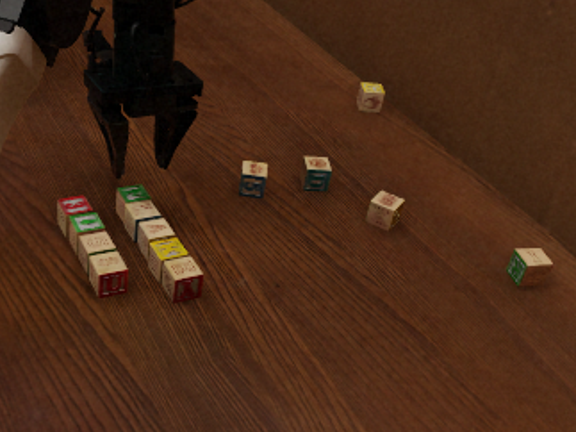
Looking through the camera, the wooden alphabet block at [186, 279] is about 780 mm away.
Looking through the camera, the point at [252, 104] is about 1159 mm away.
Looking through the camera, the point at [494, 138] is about 1066 mm away.
